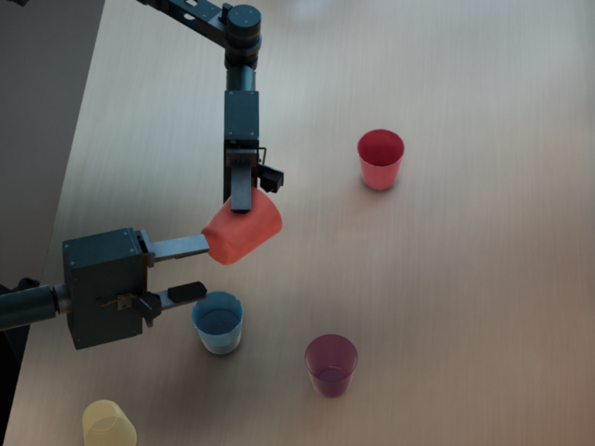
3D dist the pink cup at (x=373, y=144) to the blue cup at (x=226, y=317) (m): 0.39
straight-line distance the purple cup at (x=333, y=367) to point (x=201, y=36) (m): 0.71
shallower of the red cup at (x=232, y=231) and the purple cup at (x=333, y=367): red cup
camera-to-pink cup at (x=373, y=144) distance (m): 2.05
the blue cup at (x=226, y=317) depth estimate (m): 1.89
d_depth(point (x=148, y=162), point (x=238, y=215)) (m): 0.59
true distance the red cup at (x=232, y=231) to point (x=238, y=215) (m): 0.02
